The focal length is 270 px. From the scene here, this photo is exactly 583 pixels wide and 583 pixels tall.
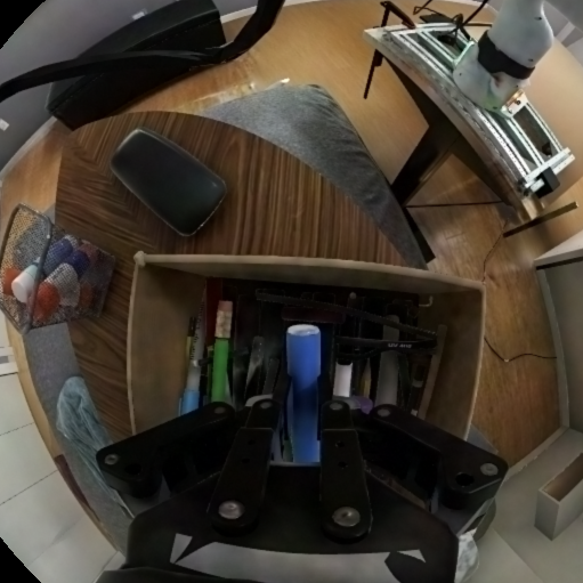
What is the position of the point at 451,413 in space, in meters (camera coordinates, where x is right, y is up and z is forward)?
(0.099, -0.078, 0.140)

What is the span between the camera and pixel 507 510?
75.6cm

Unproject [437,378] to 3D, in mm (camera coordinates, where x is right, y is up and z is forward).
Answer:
(103, -62, 169)

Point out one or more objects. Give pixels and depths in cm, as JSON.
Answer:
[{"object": "black case", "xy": [187, 181], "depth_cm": 21.7}, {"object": "mesh cup", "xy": [105, 282], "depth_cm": 25.5}]

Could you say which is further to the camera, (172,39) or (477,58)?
(172,39)

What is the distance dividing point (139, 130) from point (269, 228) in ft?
0.615

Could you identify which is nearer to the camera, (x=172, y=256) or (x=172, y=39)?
(x=172, y=256)

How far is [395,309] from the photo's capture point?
0.192 metres

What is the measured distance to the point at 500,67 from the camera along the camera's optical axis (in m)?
0.268

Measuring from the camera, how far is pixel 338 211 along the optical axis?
23.7 centimetres

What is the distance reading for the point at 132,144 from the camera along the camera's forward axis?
22.6 centimetres

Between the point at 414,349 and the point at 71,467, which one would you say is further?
the point at 71,467

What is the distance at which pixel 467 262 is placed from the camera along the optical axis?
1127 millimetres

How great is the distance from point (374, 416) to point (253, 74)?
179.4 centimetres

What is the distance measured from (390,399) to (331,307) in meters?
0.083

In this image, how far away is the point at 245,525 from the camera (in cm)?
4.4

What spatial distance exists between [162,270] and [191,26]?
1689 millimetres

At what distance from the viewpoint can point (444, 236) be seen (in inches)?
44.96
